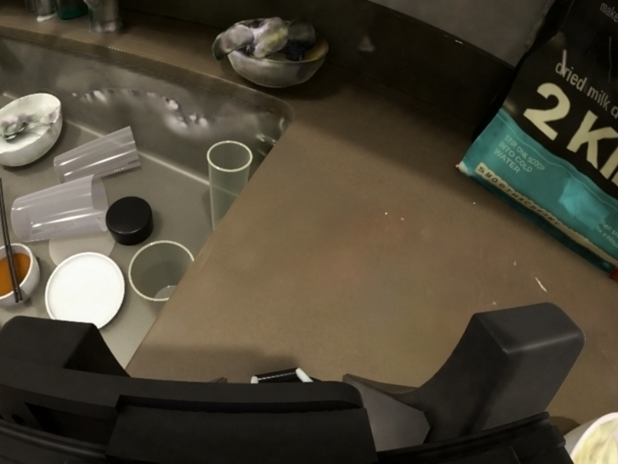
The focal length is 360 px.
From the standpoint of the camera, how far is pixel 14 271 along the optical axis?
346 millimetres

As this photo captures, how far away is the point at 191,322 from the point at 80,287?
0.907 feet

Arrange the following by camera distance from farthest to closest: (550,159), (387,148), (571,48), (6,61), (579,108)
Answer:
(6,61), (387,148), (550,159), (579,108), (571,48)

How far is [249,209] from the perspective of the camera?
29.6 centimetres

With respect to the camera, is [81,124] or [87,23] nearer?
[87,23]

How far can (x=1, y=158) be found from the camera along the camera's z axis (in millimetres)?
426

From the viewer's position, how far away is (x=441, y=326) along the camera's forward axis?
0.884 ft

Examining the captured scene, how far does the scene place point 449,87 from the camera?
0.433 metres

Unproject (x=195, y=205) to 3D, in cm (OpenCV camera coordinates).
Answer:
(-17.1, -4.0, 51.7)

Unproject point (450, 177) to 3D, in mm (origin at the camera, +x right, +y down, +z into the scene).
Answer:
(160, -61, 377)

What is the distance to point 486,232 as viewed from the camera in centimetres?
34.1

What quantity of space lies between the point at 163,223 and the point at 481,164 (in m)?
0.428

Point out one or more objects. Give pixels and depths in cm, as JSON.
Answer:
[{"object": "white saucer", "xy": [90, 273], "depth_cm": 41.4}, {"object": "translucent container", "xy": [88, 194], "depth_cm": 39.5}]

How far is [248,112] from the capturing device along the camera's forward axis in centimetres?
41.8

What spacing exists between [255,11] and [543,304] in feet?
1.718

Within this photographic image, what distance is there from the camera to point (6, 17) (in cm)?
44.5

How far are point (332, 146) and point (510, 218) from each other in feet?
0.720

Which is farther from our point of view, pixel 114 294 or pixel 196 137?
pixel 196 137
